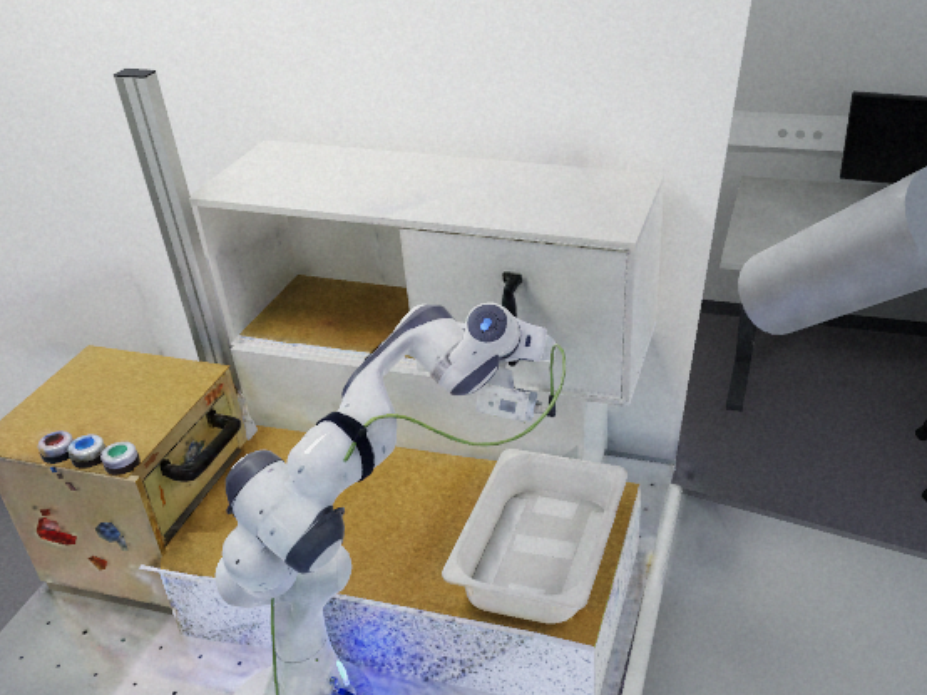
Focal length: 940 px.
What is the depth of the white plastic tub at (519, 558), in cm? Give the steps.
Physical span ≈ 29.3 cm
Edges: (471, 512), (602, 554)
Apparent span = sqrt((602 - 471)^2 + (554 - 512)^2) = 138 px
Depth = focal length * physical span / apparent span = 940 * 29.3 / 138 = 199.6 cm
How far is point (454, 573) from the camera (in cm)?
184.5
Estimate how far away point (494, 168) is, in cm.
217.3
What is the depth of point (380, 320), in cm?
236.5
